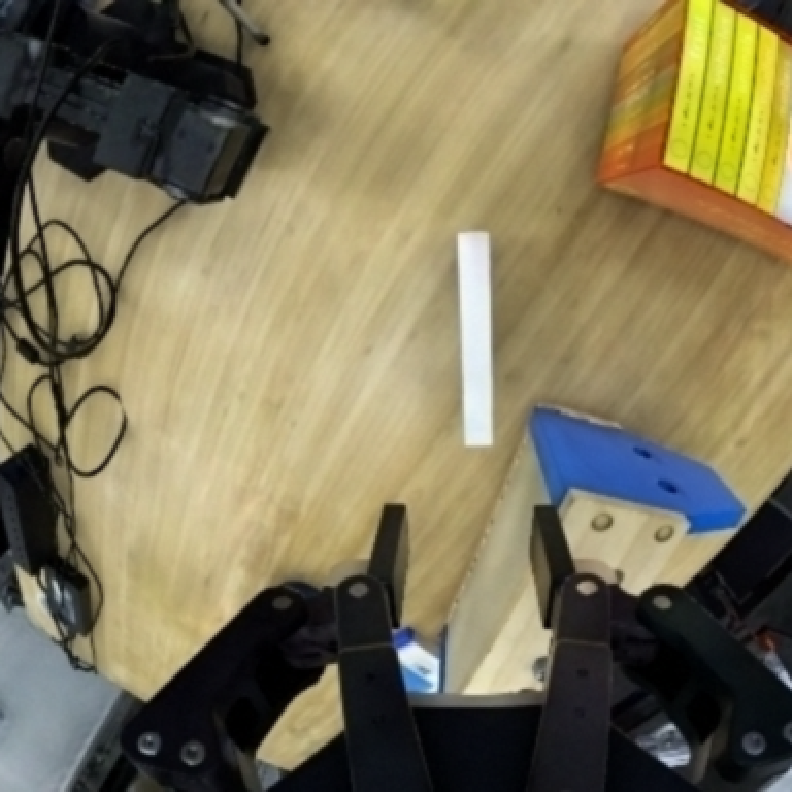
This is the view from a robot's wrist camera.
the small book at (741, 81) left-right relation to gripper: Right.
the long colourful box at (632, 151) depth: 0.188 m.
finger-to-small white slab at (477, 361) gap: 0.080 m.
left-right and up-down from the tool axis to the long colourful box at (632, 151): Right 0.084 m / up 0.145 m.
